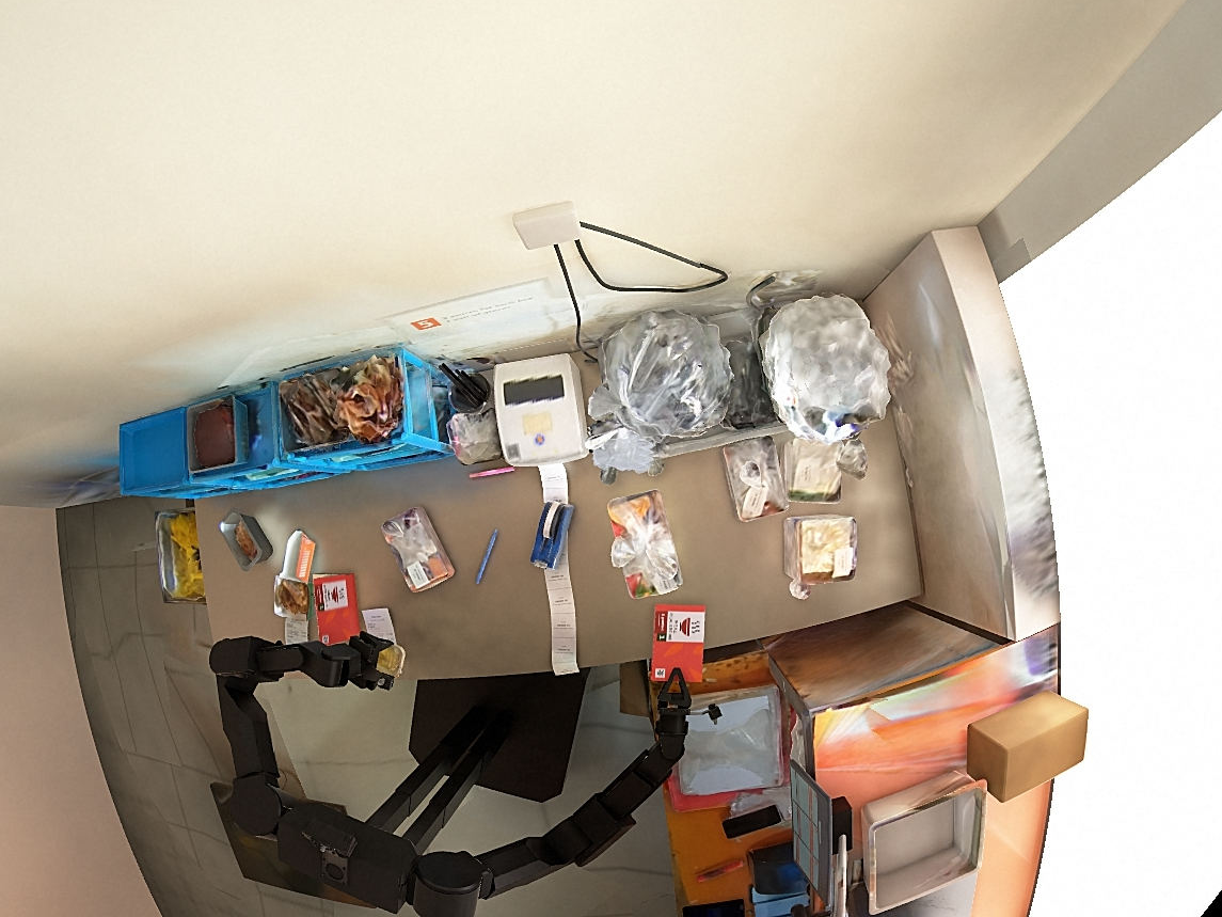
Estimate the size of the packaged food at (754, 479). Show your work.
Real size: about 17.2 cm
Opposite edges: (745, 439), (764, 517)
Apparent size = sqrt((764 - 745)^2 + (517 - 439)^2) = 80 px
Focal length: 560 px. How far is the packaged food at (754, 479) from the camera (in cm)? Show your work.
Depth = focal length * real size / apparent size = 560 * 17.2 / 80 = 120.4 cm
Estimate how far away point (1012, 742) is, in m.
0.595
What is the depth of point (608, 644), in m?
1.209
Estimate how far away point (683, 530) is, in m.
1.229
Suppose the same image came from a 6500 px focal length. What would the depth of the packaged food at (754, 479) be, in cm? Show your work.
Depth = focal length * real size / apparent size = 6500 * 17.2 / 80 = 1397.5 cm
